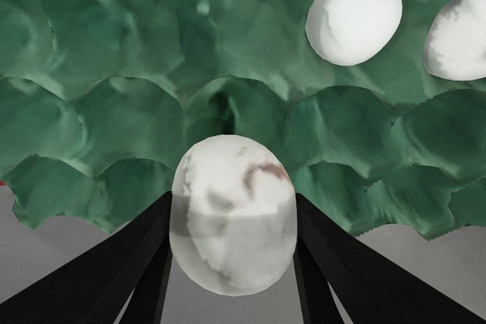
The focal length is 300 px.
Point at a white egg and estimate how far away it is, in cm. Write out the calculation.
Position in the image: (214, 239)
Opposite edges: (233, 135), (233, 295)
Span in the image = 295 - 135 = 160 px
True span ≈ 5.1 cm
Distance from the camera = focal length * true span / span in the image = 300 * 5.1 / 160 = 9.6 cm
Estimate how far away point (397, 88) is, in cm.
13.5
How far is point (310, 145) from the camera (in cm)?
17.1
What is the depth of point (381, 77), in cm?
14.0
